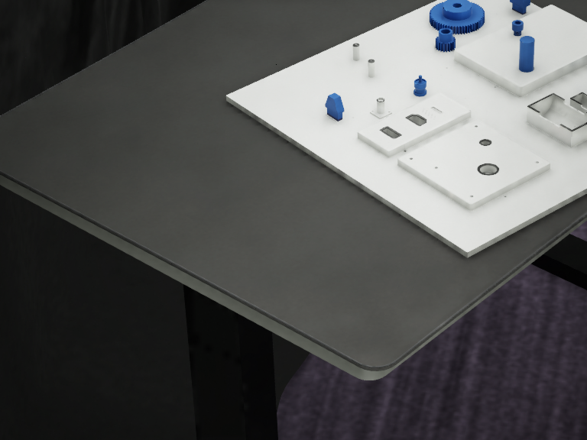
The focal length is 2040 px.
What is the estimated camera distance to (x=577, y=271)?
10.257ft

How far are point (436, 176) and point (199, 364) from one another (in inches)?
14.09

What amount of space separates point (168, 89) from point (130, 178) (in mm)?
173

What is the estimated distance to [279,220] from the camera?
2.03m

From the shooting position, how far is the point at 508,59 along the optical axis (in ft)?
7.29

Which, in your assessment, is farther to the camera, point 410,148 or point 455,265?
point 410,148

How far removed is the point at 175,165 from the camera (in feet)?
6.94

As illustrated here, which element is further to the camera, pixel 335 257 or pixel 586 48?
pixel 586 48

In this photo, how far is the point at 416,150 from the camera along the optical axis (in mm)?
2093

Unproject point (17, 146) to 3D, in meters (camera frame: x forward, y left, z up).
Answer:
(2.157, 0.292, 0.078)

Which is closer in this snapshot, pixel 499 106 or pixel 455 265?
pixel 455 265

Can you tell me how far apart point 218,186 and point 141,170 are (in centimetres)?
8.8

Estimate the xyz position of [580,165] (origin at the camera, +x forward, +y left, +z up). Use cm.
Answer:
(207.6, -29.2, 5.6)

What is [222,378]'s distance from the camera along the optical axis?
220.1 cm

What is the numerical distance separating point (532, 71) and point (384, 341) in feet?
1.52

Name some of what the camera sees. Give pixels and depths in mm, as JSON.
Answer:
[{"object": "large blue gear", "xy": [472, 14], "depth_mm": 2313}, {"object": "large blue peg", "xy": [529, 55], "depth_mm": 2189}, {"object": "small blue block", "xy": [337, 106], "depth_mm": 2151}, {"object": "small blue gear", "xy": [445, 40], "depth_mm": 2262}]

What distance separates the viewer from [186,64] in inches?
89.78

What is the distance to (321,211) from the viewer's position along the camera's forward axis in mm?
2039
